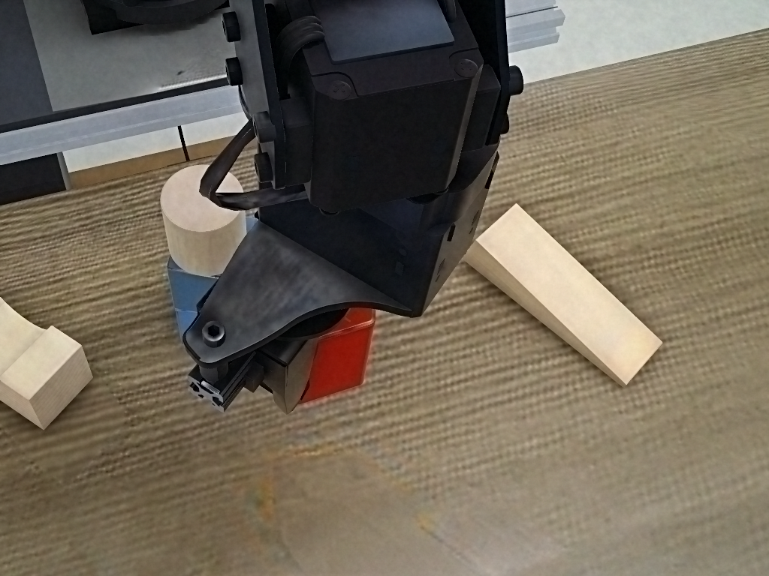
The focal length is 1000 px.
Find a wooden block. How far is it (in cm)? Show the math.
Position in the image: (496, 250)
Edge pixels: (487, 229), (644, 364)
Size in pixels = √((644 − 487)² + (364 − 229)²) = 207 px
Actual size ≈ 8.9 cm
Distance from the camera = focal length × actual size ÷ size in pixels = 1000 × 8.9 ÷ 207 = 43.0 cm
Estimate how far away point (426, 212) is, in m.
0.20
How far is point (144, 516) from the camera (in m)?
0.38
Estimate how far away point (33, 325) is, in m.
0.40
